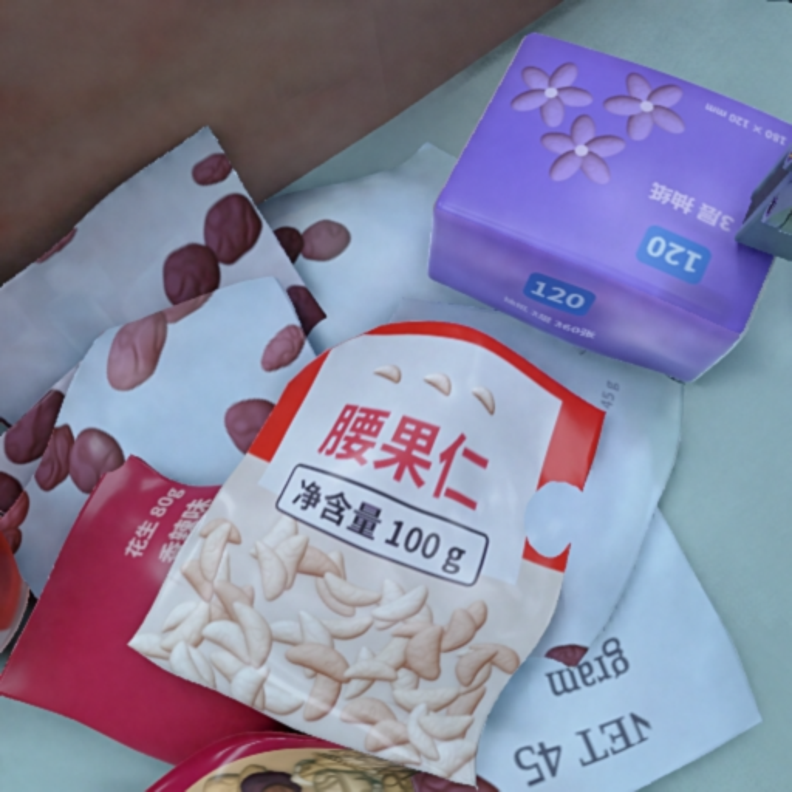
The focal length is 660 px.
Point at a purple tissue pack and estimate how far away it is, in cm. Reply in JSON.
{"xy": [573, 251], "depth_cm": 25.4}
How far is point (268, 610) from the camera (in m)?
0.245
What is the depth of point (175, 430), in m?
0.297
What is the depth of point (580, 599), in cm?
26.2
